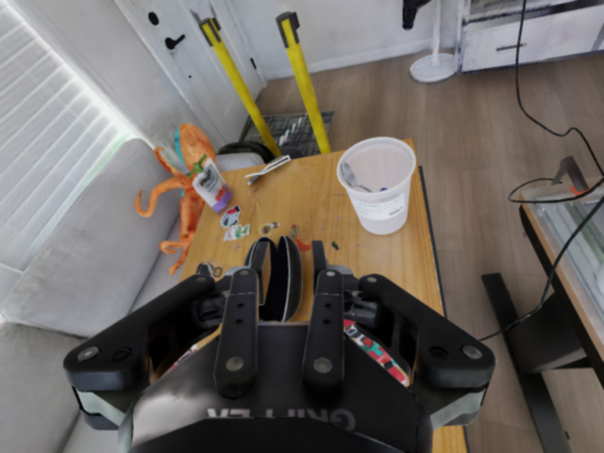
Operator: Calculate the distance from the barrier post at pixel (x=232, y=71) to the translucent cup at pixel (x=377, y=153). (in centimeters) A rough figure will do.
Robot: 139 centimeters
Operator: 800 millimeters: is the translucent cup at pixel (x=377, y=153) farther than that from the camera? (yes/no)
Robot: no
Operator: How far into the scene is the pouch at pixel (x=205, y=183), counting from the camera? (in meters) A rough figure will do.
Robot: 0.64 meters
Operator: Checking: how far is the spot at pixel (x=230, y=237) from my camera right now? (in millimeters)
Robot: 640 millimeters
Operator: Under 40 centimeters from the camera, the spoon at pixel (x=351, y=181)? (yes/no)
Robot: no
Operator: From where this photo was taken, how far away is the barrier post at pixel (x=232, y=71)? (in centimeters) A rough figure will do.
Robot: 157 centimeters
